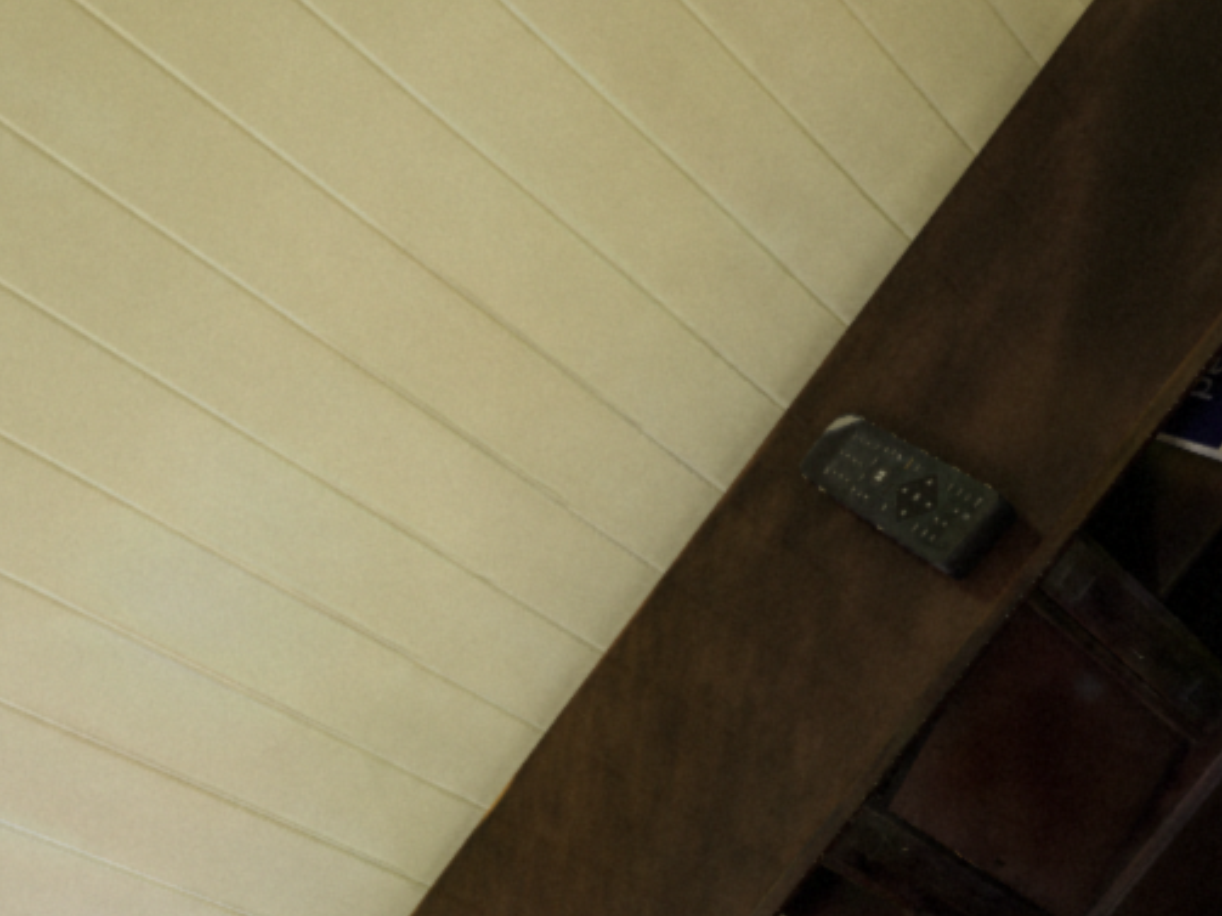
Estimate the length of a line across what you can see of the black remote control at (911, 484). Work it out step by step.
Actual size ~ 5.6 cm
Endpoints: (881, 530), (932, 455)
Apparent size = sqrt((932 - 881)**2 + (530 - 455)**2) = 91 px
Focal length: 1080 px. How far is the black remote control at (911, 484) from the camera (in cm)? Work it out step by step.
Depth = focal length * actual size / apparent size = 1080 * 5.6 / 91 = 66.5 cm
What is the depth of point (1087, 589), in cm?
64.6
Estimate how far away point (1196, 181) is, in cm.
66.2
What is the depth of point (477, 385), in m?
0.788
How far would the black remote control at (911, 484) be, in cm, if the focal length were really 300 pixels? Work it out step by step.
Depth = focal length * actual size / apparent size = 300 * 5.6 / 91 = 18.5 cm
